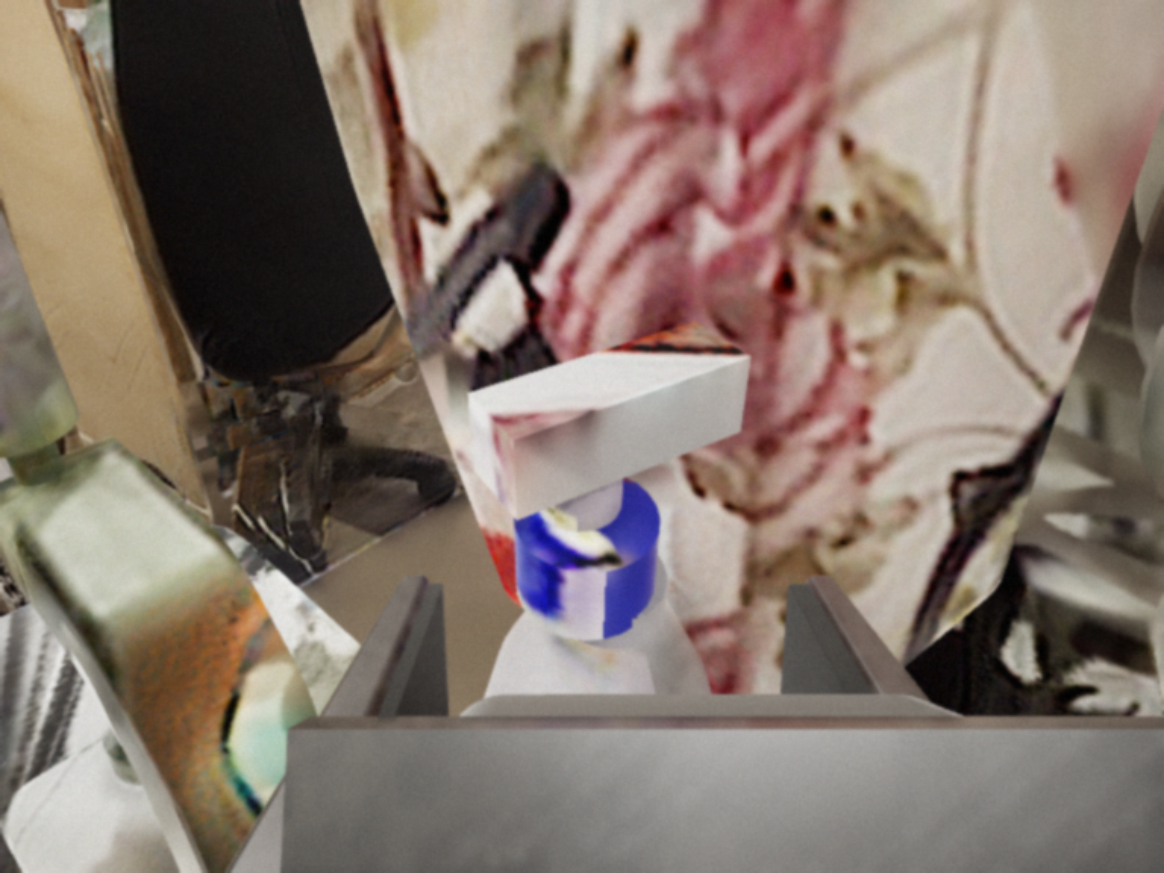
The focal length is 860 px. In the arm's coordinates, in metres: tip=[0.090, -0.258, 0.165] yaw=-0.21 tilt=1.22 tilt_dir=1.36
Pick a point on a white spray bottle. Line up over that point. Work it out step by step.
White spray bottle: pixel (696, 393)
Going straight down, the gripper lands: below the picture
Gap right in the picture ≈ 0.015 m
Gap up in the picture ≈ 0.040 m
Picture right, in the arm's axes = (cos(yaw), sin(yaw)) = (cos(-0.21), sin(-0.21)) = (0.978, -0.208)
Picture up, in the arm's axes = (-sin(yaw), cos(yaw)) = (0.208, 0.978)
Move = gap right * picture right + gap up * picture up = 0.015 * (0.978, -0.208) + 0.040 * (0.208, 0.978) = (0.023, 0.036) m
Goal = tip + move = (0.090, -0.258) + (0.023, 0.036) = (0.113, -0.222) m
Distance to move = sqrt(0.023^2 + 0.036^2) = 0.043 m
Lined up already (within 0.02 m)? 0.043 >= 0.02, so no
